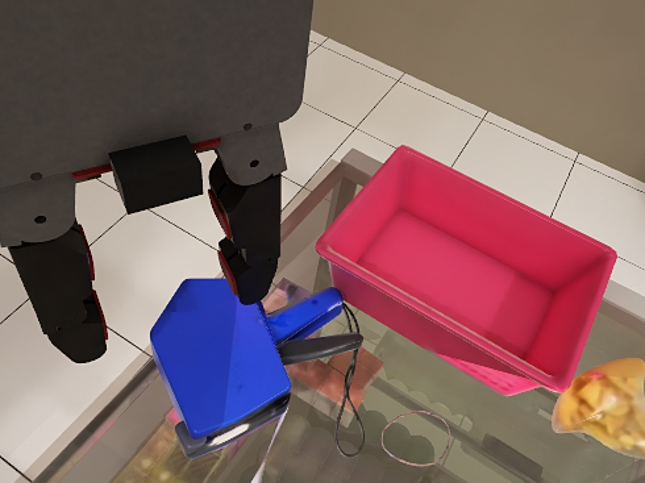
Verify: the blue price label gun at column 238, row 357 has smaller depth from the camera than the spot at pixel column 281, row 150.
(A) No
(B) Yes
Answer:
(A) No
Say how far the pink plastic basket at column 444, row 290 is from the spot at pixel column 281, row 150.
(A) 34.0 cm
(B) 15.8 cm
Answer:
(A) 34.0 cm
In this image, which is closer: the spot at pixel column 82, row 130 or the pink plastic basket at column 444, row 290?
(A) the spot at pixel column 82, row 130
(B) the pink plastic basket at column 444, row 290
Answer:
(A) the spot at pixel column 82, row 130
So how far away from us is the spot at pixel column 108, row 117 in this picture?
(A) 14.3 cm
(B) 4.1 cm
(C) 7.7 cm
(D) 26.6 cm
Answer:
(D) 26.6 cm
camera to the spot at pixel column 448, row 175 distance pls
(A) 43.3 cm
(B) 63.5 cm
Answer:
(B) 63.5 cm
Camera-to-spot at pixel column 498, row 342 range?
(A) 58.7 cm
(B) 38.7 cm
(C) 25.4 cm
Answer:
(A) 58.7 cm
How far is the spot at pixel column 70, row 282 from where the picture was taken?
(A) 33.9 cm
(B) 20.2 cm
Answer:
(A) 33.9 cm
